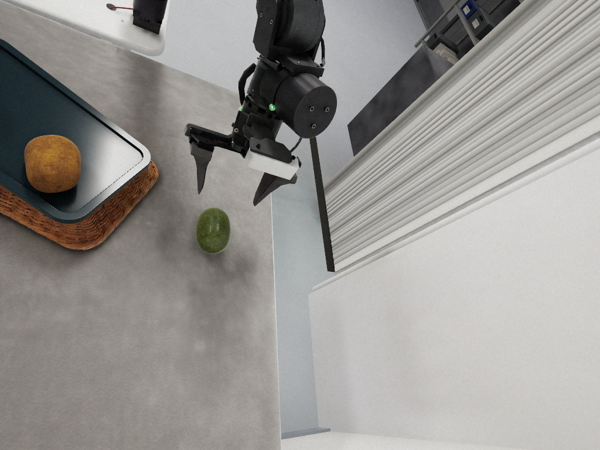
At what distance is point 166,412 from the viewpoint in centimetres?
42.3

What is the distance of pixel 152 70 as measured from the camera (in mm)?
658

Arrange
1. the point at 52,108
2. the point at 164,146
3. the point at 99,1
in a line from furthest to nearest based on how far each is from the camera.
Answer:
1. the point at 99,1
2. the point at 164,146
3. the point at 52,108

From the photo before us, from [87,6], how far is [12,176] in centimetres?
45.6

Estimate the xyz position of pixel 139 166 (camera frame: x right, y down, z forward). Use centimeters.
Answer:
(-23.6, -8.7, 47.2)

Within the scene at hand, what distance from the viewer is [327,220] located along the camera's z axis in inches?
71.33

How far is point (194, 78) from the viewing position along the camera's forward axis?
709mm

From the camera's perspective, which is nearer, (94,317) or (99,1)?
(94,317)

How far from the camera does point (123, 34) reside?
0.655m

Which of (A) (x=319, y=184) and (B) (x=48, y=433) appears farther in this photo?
(A) (x=319, y=184)

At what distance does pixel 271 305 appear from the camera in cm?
56.8

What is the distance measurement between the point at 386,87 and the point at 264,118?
1.874 m

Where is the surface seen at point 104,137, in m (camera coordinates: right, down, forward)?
(-0.286, -0.128, 0.468)

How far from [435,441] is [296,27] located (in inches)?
39.46

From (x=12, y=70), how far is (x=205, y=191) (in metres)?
0.310

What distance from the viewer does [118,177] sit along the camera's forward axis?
0.453 m

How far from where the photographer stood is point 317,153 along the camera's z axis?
2024 millimetres
